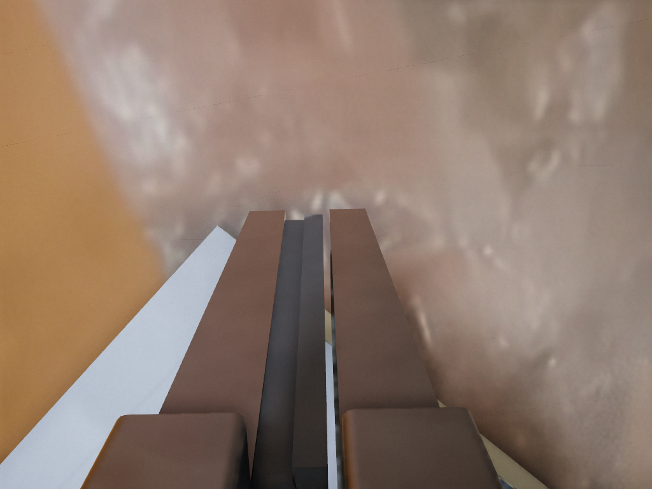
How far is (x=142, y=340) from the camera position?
131mm

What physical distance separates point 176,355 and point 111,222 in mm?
29

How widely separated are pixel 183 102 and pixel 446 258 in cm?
5.6

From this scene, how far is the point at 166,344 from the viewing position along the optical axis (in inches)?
5.17

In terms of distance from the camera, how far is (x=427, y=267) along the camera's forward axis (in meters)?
0.13

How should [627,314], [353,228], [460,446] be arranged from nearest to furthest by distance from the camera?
1. [460,446]
2. [353,228]
3. [627,314]

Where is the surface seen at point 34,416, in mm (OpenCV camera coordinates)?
(-61, 36, 141)

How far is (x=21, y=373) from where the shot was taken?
0.14 m

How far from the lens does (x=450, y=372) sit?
137 millimetres

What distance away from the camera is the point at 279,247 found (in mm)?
67

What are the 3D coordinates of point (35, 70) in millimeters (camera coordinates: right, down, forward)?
(-49, -29, 113)

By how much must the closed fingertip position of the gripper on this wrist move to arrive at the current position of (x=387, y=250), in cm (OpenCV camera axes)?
(1.4, -0.2, 4.8)

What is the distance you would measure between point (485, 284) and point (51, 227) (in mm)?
83

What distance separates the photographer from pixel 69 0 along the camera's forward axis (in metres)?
0.11

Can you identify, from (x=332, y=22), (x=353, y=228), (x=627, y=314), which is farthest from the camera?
(x=627, y=314)

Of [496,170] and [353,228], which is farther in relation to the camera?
[496,170]

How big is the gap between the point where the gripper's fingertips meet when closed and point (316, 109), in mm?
46

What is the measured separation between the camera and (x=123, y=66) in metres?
0.11

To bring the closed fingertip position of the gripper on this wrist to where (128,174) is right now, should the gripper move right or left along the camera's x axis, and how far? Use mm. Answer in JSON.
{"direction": "left", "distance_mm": 34}

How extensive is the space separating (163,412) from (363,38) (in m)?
0.08

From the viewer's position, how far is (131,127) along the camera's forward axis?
0.384ft

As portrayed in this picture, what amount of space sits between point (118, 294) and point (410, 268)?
57mm

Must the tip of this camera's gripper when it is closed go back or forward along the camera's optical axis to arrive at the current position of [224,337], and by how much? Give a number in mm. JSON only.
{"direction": "back", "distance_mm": 28}

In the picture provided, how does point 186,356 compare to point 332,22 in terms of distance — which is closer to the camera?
point 186,356

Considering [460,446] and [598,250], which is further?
[598,250]

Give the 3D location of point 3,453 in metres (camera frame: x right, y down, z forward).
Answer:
(-0.070, 0.045, 0.145)
